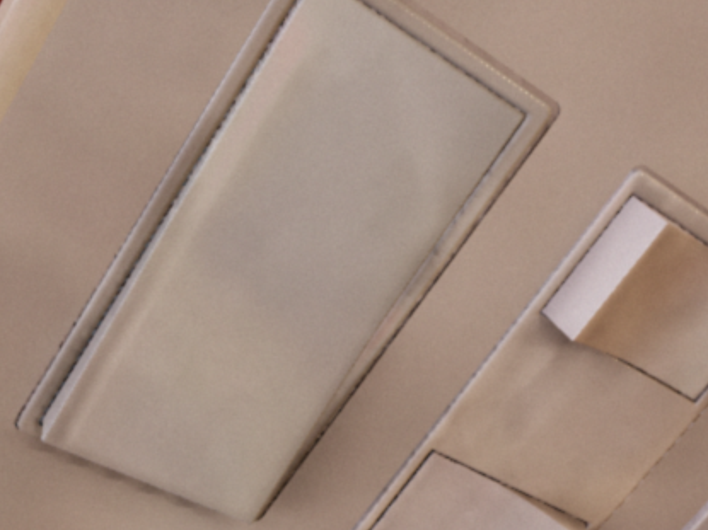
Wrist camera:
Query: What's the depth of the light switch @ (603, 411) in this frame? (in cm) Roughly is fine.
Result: The depth is 12 centimetres.
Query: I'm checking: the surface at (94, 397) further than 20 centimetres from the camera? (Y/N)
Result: N
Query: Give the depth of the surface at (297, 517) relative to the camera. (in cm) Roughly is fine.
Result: 12 centimetres.
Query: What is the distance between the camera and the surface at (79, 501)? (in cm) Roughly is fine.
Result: Close to 12 centimetres.
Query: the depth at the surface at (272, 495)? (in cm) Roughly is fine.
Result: Approximately 12 centimetres.
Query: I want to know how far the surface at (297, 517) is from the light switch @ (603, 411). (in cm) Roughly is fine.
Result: ~4 centimetres
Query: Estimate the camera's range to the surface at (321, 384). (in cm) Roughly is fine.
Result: The depth is 11 centimetres.
